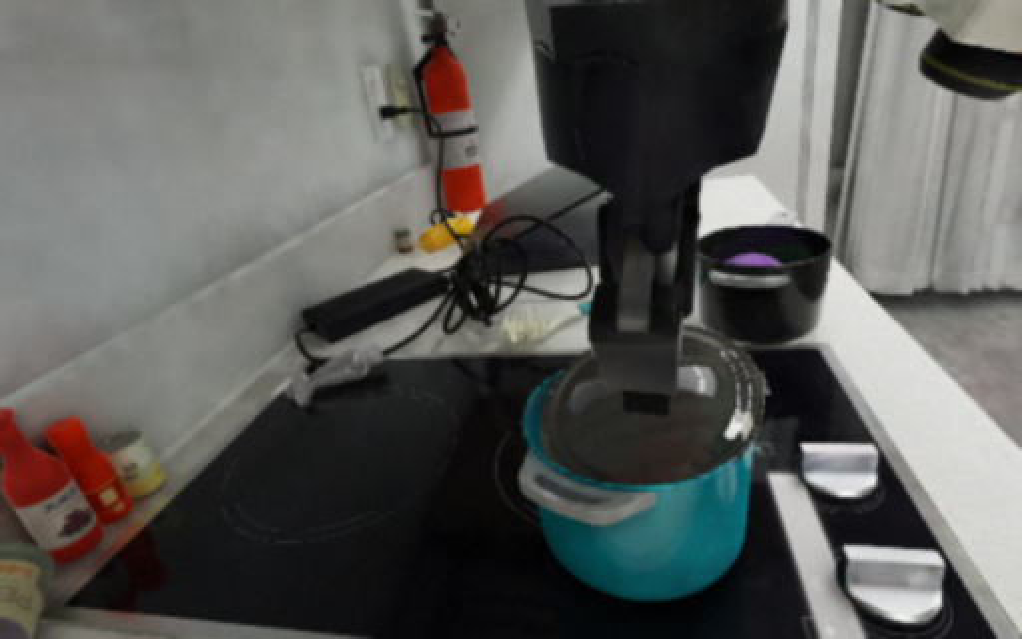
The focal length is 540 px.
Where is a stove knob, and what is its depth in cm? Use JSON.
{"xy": [915, 576], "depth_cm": 24.4}
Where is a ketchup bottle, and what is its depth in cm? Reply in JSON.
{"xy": [66, 434], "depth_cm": 35.4}
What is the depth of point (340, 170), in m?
0.781
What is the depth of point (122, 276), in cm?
44.6
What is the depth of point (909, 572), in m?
0.244
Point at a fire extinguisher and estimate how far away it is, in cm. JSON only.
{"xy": [462, 142], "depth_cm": 104.0}
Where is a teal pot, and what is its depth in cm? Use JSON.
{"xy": [677, 548], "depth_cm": 24.0}
